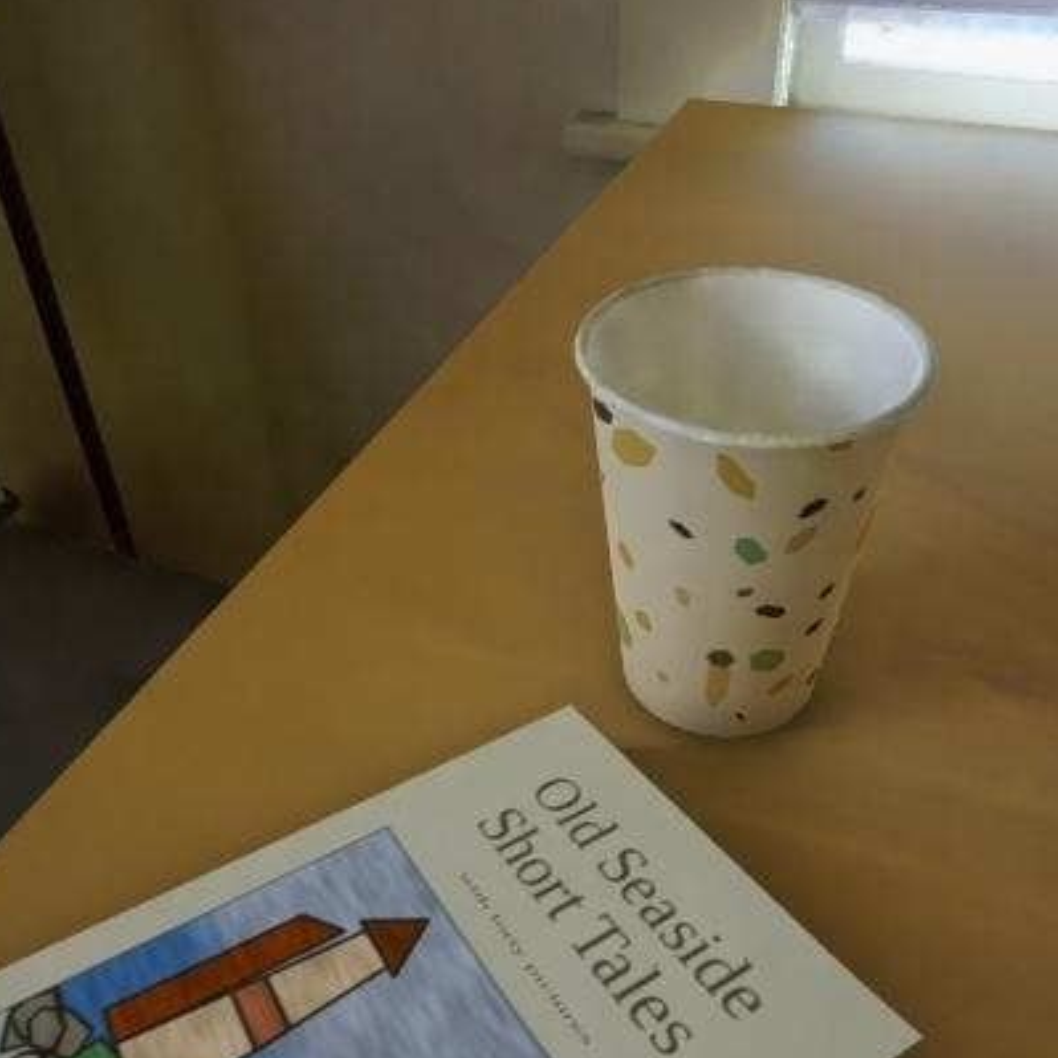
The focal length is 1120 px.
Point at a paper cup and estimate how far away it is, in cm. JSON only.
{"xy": [722, 388], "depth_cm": 33.1}
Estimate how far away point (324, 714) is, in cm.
33.5
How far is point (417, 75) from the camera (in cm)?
92.5
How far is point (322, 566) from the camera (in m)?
0.391
